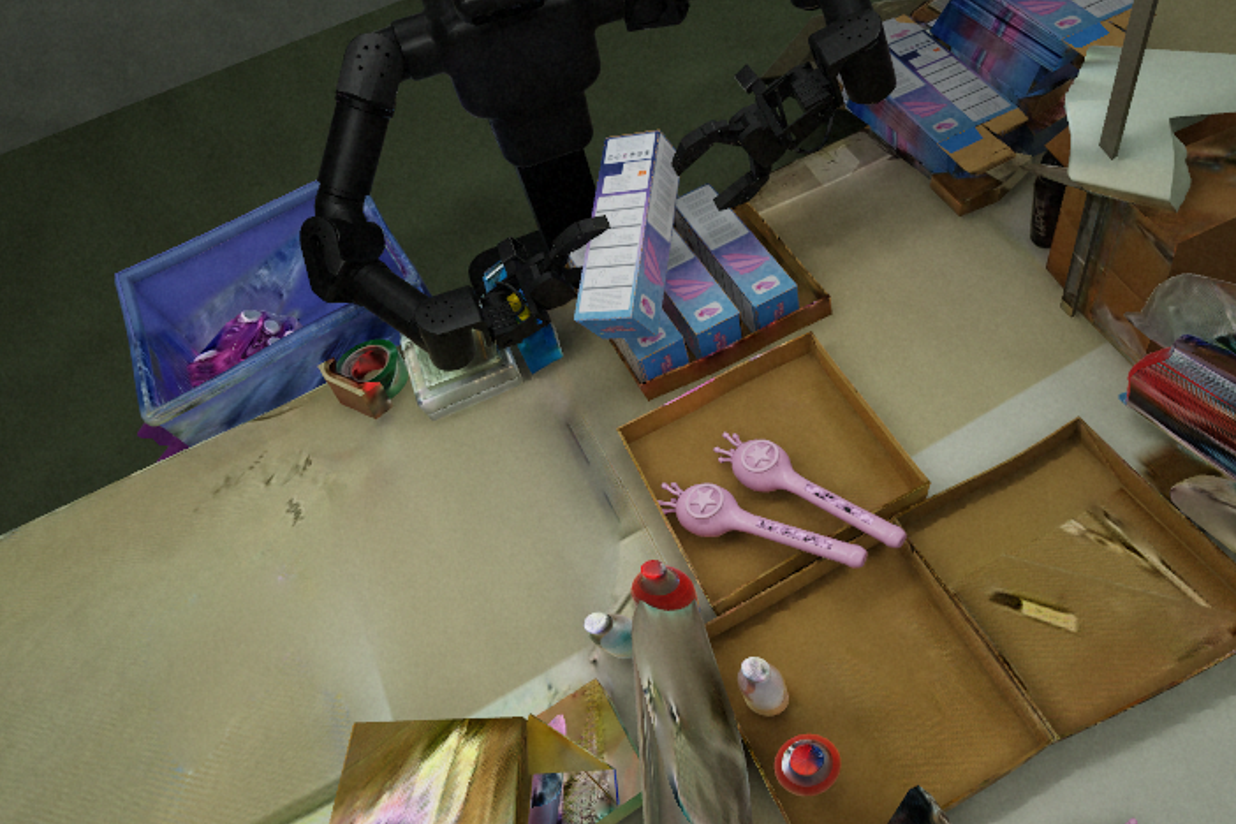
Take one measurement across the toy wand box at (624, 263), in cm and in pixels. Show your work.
True size ≈ 33.3 cm
Endpoints: (614, 337), (643, 132)
Size in pixels = √((643 − 614)² + (337 − 132)²) = 207 px
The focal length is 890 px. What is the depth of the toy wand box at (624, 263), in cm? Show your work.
Depth = focal length × true size ÷ size in pixels = 890 × 33.3 ÷ 207 = 143.2 cm
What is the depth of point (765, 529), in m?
1.29
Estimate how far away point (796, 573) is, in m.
1.26
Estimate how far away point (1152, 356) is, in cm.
129.4
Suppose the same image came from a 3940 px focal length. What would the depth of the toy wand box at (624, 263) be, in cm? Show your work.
Depth = focal length × true size ÷ size in pixels = 3940 × 33.3 ÷ 207 = 633.8 cm
